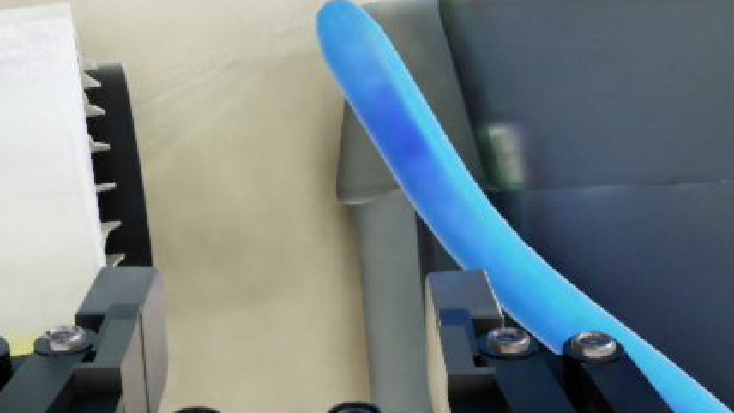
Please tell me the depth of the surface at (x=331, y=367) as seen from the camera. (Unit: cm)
28.3
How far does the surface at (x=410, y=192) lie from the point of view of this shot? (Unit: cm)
19.2
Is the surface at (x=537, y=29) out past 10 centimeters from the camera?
Yes
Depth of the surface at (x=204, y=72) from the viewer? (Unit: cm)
27.4
